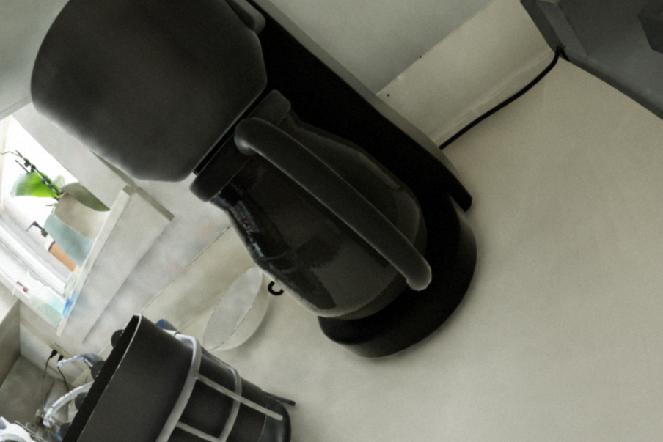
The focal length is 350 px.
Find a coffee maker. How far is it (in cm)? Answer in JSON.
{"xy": [325, 187], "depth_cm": 14.2}
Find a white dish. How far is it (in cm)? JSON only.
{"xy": [251, 287], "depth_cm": 50.3}
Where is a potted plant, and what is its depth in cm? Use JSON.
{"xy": [79, 212], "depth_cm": 57.1}
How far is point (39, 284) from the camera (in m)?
0.82
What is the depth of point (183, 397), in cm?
16.0
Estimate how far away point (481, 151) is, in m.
0.32
